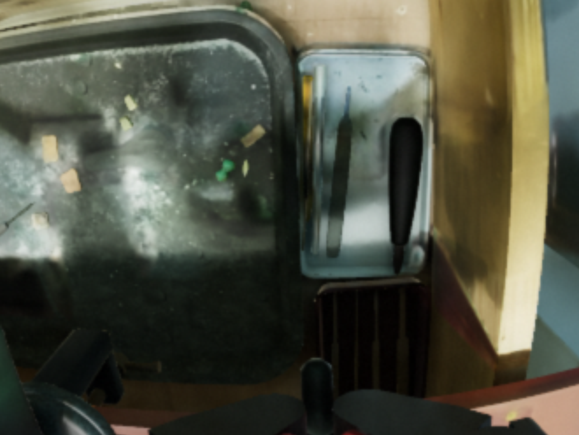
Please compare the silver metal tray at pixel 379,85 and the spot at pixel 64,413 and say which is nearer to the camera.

the spot at pixel 64,413

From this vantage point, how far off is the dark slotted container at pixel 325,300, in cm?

40.6cm

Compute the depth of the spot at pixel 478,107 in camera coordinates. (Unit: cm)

26.2cm

